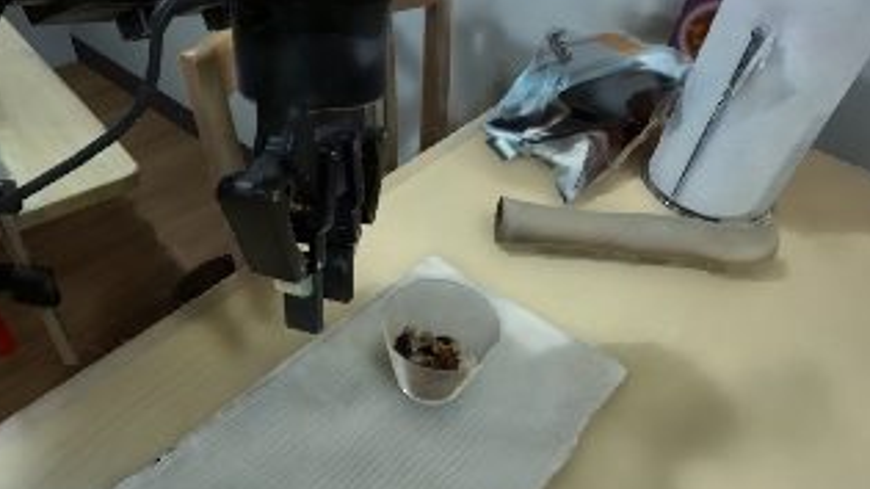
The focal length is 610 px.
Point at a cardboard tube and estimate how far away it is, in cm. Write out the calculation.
Location: (725, 252)
Edges: (494, 219), (778, 248)
Size in the image = sqrt((778 - 494)**2 + (248 - 219)**2) = 285 px
Physical size ~ 28.4 cm
Depth = focal length * physical size / size in the image = 610 * 28.4 / 285 = 60.8 cm
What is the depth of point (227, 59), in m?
0.675
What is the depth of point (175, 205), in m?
1.808
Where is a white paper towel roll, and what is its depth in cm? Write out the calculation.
Location: (805, 48)
Edges: (721, 6), (847, 90)
Size in the image = sqrt((847 - 721)**2 + (90 - 6)**2) = 151 px
Physical size ~ 14.0 cm
Depth = focal length * physical size / size in the image = 610 * 14.0 / 151 = 56.6 cm
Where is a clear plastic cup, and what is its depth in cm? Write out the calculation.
Location: (457, 310)
Edges: (392, 293), (474, 375)
Size in the image = sqrt((474 - 392)**2 + (375 - 293)**2) = 116 px
Physical size ~ 9.0 cm
Depth = focal length * physical size / size in the image = 610 * 9.0 / 116 = 47.3 cm
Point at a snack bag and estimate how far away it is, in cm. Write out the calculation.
Location: (556, 70)
Edges: (544, 160), (633, 36)
Size in the image = sqrt((633 - 544)**2 + (160 - 36)**2) = 153 px
Physical size ~ 17.0 cm
Depth = focal length * physical size / size in the image = 610 * 17.0 / 153 = 67.8 cm
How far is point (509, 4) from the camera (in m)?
1.067
